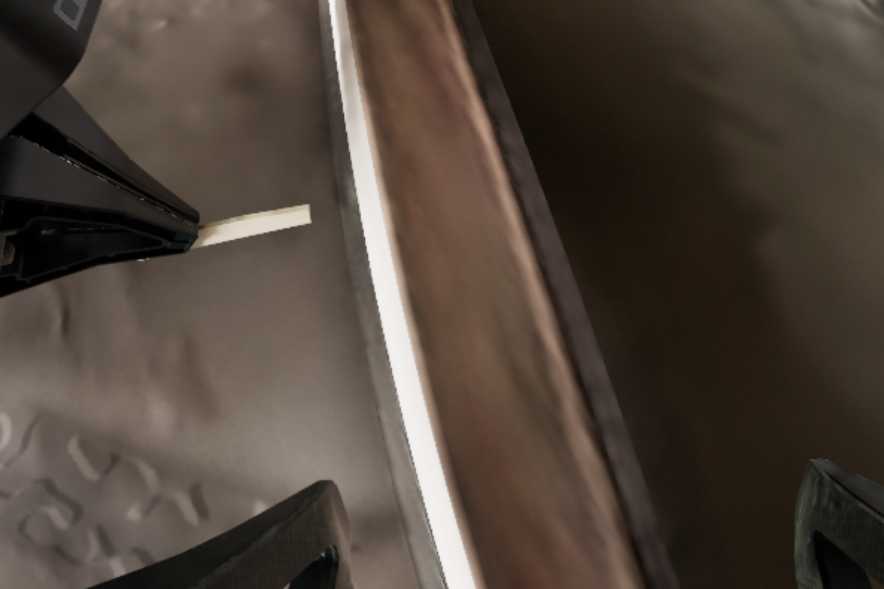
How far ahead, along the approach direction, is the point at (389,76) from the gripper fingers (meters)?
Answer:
0.092 m or so.
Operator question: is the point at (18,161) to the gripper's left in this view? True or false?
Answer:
True.
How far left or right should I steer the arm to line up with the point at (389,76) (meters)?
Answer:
It's 0.050 m to the left.
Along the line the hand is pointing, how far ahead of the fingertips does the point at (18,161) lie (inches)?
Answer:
1.5 in forward.
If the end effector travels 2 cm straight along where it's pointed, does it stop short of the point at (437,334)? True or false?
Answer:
True.
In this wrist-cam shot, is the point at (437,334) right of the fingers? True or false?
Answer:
False.
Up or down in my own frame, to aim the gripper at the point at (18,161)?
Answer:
For pointing at the point at (18,161), the required vertical shift in gripper coordinates is up.
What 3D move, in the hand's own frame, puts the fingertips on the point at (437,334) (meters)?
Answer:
It's 0.028 m to the left, 0.014 m up and 0.039 m forward.
